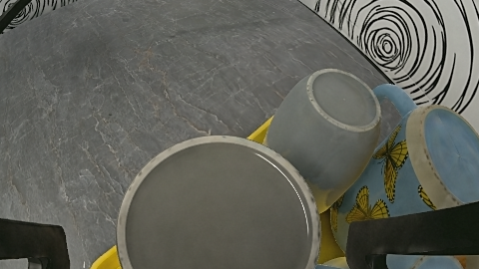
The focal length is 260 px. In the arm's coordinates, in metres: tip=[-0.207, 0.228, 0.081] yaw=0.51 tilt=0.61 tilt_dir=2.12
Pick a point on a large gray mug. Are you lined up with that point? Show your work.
Large gray mug: at (182, 256)
Spot straight below the gripper: (205, 259)
Error right in the image ≈ -0.008 m
Error up in the image ≈ 0.001 m
Image right, in the arm's axes = (cos(yaw), sin(yaw)) = (cos(0.51), sin(0.51)) = (0.873, 0.488)
Image up, in the arm's axes = (-sin(yaw), cos(yaw)) = (-0.488, 0.873)
Move = error right × image right + error up × image up = -0.008 × (0.873, 0.488) + 0.001 × (-0.488, 0.873) = (-0.007, -0.003) m
Goal = tip + move = (-0.207, 0.228) + (-0.007, -0.003) = (-0.214, 0.225) m
Distance to move = √((-0.007)² + (-0.003)²) = 0.008 m
Lined up (within 0.02 m)? 0.008 < 0.02, so yes
